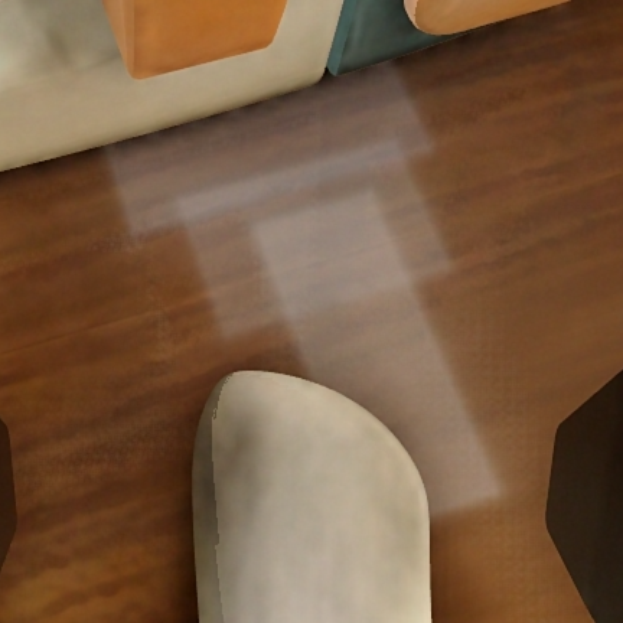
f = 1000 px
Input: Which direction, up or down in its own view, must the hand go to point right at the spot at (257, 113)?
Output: Up.
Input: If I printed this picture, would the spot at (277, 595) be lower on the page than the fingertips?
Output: Yes.
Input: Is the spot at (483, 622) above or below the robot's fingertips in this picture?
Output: Below.
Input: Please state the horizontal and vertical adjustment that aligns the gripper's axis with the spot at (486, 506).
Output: 2.7 cm right; 1.8 cm down.
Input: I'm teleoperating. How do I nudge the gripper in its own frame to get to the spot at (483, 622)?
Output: 2.6 cm right; 2.8 cm down; 1.2 cm forward.
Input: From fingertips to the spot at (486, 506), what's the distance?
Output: 3.9 cm.
